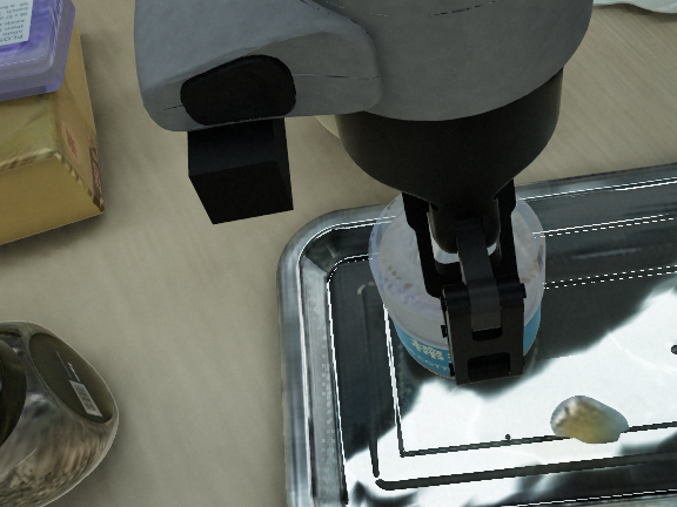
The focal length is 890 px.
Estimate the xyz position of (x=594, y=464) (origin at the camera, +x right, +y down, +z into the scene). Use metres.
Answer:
(0.117, 0.096, 0.411)

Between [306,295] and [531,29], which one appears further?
[306,295]

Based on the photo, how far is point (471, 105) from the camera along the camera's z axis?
9.34 inches

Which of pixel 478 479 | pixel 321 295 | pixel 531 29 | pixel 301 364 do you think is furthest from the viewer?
pixel 321 295

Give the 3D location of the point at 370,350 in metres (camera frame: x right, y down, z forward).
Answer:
(0.016, 0.049, 0.455)

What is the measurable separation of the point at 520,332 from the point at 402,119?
0.09 metres

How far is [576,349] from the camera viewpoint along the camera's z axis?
44.1 centimetres

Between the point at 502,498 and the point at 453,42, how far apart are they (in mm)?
256

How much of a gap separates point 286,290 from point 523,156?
0.21 m

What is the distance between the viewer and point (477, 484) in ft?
1.36

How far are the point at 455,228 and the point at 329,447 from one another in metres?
0.17

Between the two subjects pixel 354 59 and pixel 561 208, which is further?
pixel 561 208

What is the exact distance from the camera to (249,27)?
228mm

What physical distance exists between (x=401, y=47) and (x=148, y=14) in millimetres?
77

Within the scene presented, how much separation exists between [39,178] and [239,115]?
0.893 ft

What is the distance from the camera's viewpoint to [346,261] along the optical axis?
0.48 m

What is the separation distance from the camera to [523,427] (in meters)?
0.42

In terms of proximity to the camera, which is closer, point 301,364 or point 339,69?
point 339,69

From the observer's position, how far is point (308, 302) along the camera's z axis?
18.25 inches

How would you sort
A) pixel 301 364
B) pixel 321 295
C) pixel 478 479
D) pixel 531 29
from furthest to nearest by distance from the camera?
pixel 321 295
pixel 301 364
pixel 478 479
pixel 531 29

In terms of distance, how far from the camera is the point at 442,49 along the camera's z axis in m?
0.22

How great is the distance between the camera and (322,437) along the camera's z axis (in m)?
0.43

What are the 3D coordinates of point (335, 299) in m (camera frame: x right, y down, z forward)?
(-0.002, 0.025, 0.474)
